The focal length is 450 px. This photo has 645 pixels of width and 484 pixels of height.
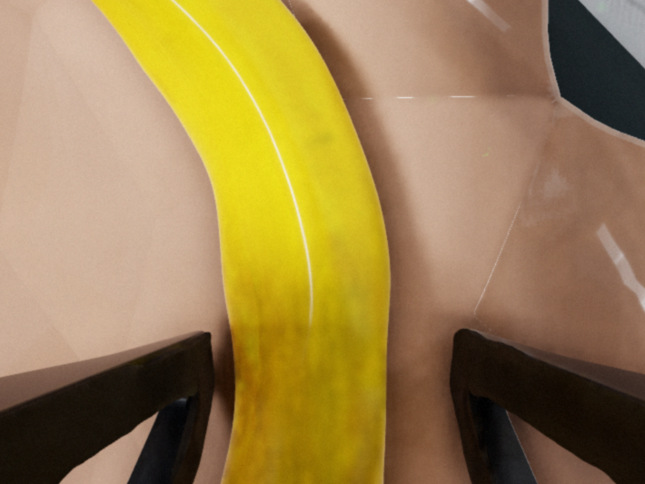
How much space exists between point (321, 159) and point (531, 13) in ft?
0.187

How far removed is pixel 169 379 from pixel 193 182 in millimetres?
53

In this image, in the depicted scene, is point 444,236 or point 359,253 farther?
point 444,236

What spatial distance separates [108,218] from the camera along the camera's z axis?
0.350ft

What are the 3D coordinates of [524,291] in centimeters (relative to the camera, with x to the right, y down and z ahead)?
(4.7, 1.1, 10.5)

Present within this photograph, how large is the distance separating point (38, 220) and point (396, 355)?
0.089 meters

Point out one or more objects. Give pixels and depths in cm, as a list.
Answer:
- yellow fruit (293, 281): 8.1 cm

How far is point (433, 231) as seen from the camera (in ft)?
0.361

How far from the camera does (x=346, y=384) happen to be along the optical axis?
79 mm

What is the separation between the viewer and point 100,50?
0.101m

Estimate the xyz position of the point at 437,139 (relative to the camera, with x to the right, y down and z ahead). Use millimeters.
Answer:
(27, -24, 107)

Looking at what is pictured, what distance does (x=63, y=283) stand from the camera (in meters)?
0.104

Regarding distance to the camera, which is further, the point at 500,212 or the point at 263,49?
the point at 500,212

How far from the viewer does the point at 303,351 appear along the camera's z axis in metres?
0.080

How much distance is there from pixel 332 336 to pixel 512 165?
60 millimetres

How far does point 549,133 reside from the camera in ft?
0.333

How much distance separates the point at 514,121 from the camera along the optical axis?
0.338 feet
